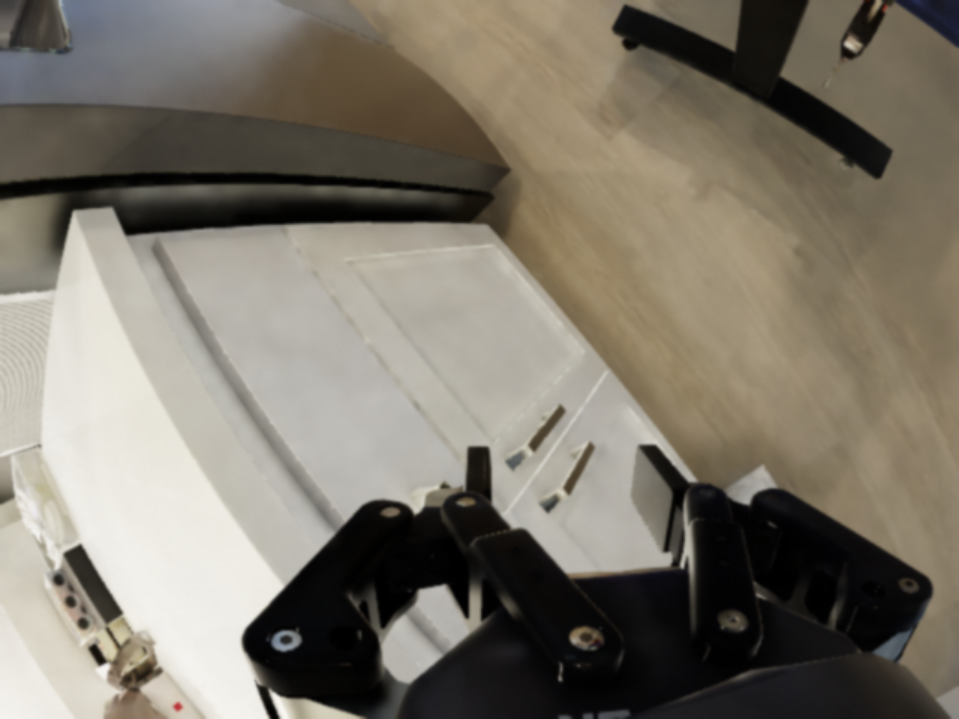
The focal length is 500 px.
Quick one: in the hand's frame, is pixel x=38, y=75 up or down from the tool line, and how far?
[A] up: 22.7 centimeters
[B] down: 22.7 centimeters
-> [A] up: 22.7 centimeters
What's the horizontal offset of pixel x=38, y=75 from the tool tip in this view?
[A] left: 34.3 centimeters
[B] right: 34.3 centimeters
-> [A] left: 34.3 centimeters
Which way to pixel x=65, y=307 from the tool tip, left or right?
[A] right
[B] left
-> [B] left
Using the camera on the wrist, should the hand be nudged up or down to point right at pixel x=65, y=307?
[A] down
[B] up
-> [B] up
